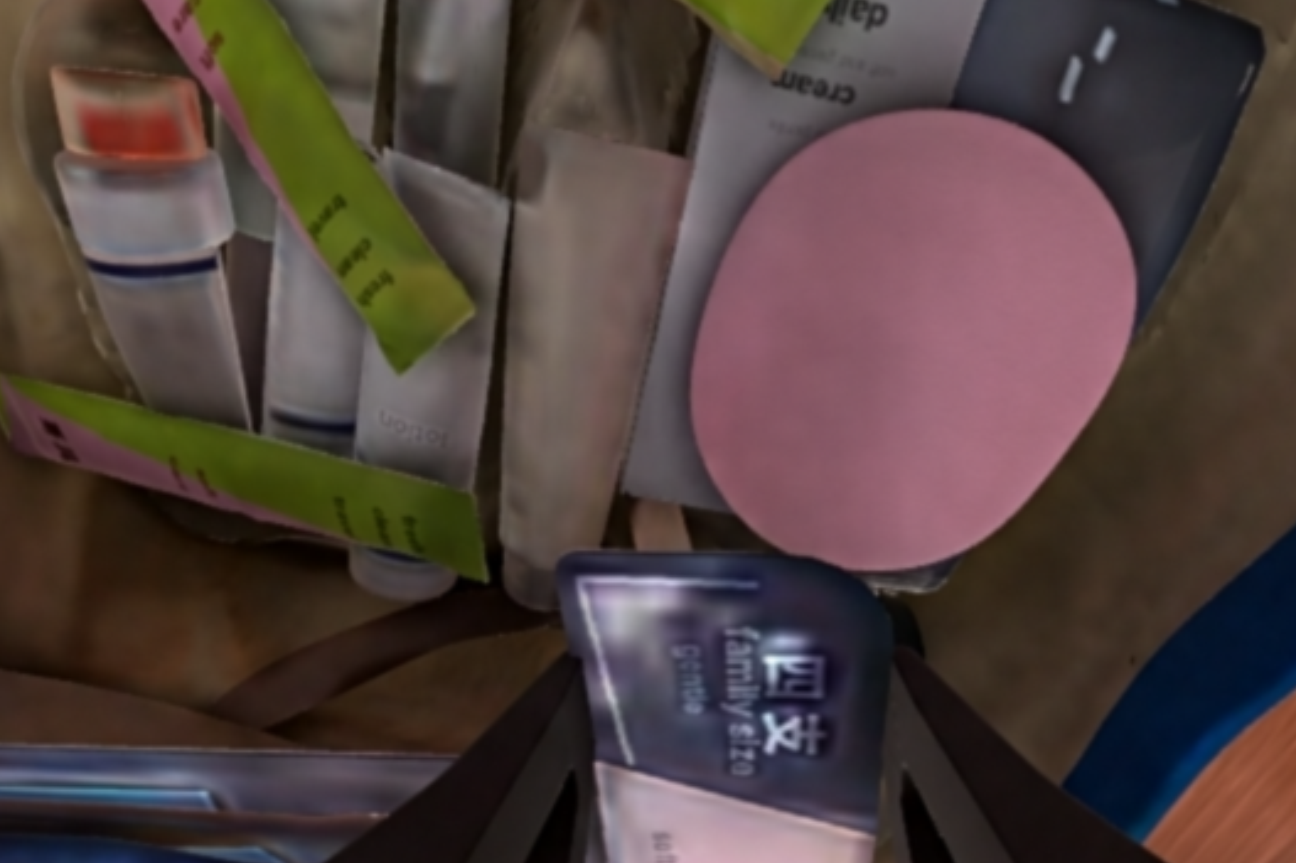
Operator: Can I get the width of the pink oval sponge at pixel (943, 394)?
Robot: 3.2 in.
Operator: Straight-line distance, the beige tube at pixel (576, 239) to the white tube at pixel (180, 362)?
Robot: 3.6 in.
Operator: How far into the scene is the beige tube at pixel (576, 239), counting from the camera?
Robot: 6.9 in.
